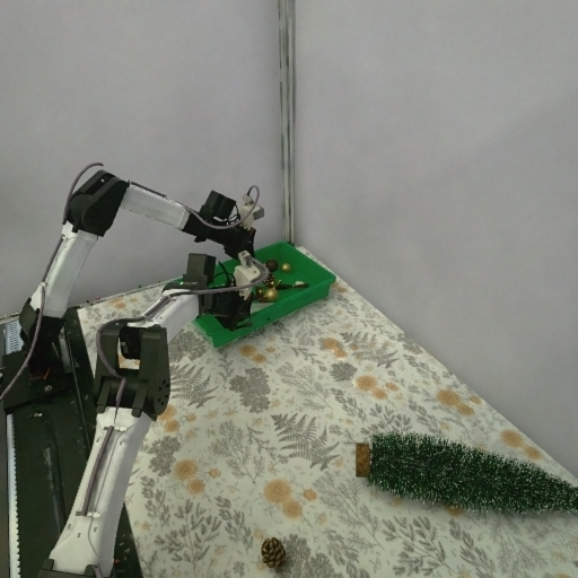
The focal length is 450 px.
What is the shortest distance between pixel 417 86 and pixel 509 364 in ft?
1.83

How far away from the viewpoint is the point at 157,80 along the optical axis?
112.7 cm

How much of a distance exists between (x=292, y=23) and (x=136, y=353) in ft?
3.20

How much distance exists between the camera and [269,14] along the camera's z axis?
117.4cm

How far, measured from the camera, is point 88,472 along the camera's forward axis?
582mm

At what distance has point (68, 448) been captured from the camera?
0.86 metres

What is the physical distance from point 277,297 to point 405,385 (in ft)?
1.34

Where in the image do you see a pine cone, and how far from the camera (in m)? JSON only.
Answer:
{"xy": [271, 552], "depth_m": 0.660}

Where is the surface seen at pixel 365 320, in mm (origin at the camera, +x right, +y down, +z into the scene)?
(196, 80, 1163)

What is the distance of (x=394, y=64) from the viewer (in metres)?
0.91

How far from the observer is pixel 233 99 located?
1239 mm

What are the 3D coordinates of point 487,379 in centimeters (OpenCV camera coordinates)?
(40.3, 18.5, 92.2)

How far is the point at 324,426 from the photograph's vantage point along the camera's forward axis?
0.89 m

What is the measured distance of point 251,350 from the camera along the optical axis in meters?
1.07

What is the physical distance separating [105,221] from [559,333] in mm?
869

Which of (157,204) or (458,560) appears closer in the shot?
(458,560)

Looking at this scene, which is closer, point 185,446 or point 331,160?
point 185,446

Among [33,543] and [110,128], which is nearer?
[33,543]
